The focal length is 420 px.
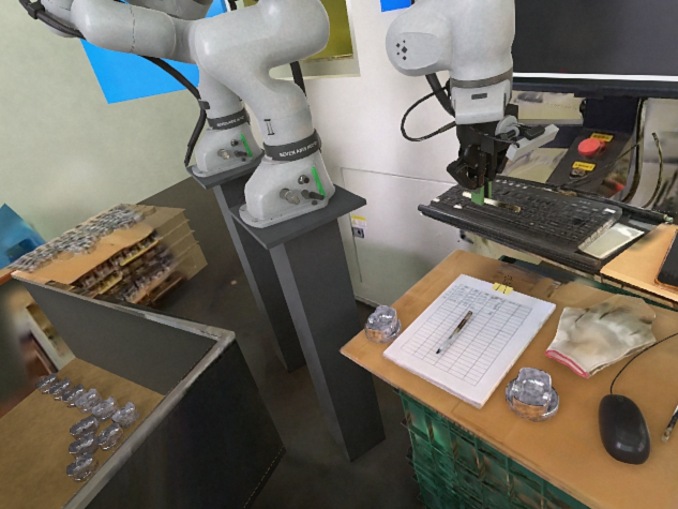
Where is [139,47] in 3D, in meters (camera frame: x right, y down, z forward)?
(-0.494, -0.513, 1.030)

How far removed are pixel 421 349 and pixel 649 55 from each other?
2.115 ft

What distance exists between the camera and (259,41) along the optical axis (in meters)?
0.75

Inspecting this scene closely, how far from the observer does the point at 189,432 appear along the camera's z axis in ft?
2.93

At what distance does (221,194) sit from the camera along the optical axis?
1287mm

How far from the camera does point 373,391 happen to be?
4.057 feet

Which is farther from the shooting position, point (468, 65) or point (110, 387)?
point (110, 387)

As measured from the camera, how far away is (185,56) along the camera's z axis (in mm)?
1150

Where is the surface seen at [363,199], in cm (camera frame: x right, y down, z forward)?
(5.1, -11.5, 89.2)

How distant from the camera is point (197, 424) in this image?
35.94 inches

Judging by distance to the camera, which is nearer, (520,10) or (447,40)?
(447,40)

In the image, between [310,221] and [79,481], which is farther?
[79,481]

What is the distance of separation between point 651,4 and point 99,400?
72.02 inches

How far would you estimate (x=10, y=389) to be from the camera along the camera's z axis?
1541 mm

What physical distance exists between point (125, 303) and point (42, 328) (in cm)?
73.4

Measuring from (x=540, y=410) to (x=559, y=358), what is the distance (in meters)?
0.13

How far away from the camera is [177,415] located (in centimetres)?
85.5
